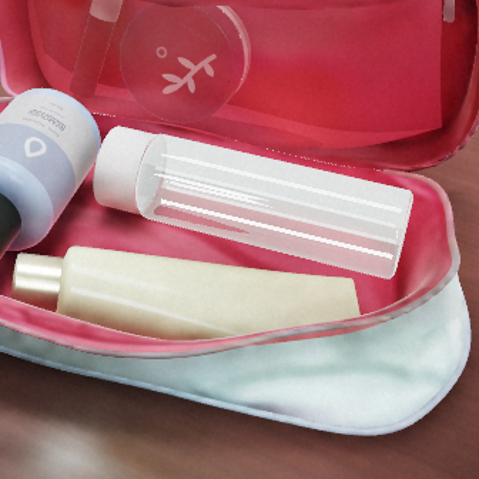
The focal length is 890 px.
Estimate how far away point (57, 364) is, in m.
0.320
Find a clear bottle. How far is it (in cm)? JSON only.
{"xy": [305, 217], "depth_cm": 34.9}
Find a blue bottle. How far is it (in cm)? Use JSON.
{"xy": [32, 171], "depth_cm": 34.4}
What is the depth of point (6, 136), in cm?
35.3
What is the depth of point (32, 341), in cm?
31.5
